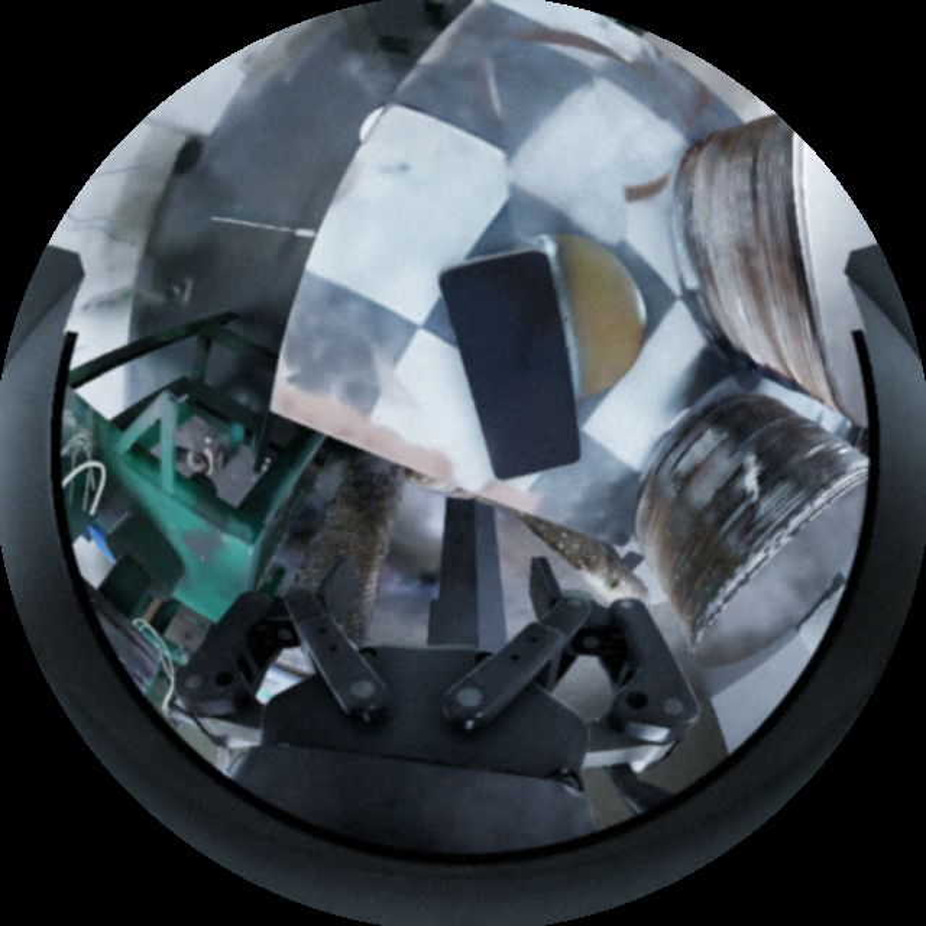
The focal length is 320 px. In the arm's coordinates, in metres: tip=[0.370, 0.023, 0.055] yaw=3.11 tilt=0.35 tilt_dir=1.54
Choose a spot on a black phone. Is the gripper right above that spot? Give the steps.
Black phone: at (494, 343)
Going straight down, the gripper lands at: (450, 455)
Error right in the image ≈ 0.031 m
Error up in the image ≈ 0.092 m
Image right, in the arm's axes = (cos(yaw), sin(yaw)) = (cos(3.11), sin(3.11)) = (-1.000, 0.032)
Image up, in the arm's axes = (-sin(yaw), cos(yaw)) = (-0.032, -1.000)
Move = error right × image right + error up × image up = 0.031 × (-1.000, 0.032) + 0.092 × (-0.032, -1.000) = (-0.034, -0.091) m
Goal = tip + move = (0.370, 0.023) + (-0.034, -0.091) = (0.336, -0.068) m
Length of the move = √((-0.034)² + (-0.091)²) = 0.097 m
Lined up (within 0.02 m)? 0.097 ≥ 0.02, so no
